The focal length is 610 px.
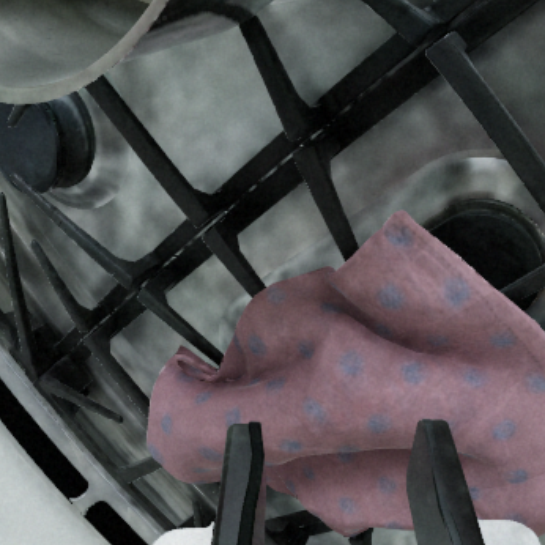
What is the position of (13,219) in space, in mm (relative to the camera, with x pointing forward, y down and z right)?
(501, -46, -229)

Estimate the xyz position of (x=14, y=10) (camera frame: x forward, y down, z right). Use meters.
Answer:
(0.231, -0.114, -0.113)

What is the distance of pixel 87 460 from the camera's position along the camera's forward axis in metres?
0.479

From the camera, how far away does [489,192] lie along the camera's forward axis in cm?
29.8

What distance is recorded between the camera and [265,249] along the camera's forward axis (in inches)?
15.39

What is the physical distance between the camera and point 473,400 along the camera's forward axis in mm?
265

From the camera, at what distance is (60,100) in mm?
380

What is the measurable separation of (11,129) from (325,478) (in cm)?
30.8

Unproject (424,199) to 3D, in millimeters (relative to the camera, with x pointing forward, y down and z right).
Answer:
(320, -40, 82)

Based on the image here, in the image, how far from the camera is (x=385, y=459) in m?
0.315

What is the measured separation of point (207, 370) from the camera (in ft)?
1.116

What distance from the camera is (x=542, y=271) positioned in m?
0.235

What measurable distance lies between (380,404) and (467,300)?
0.206 feet

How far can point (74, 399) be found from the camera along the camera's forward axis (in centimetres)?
44.9
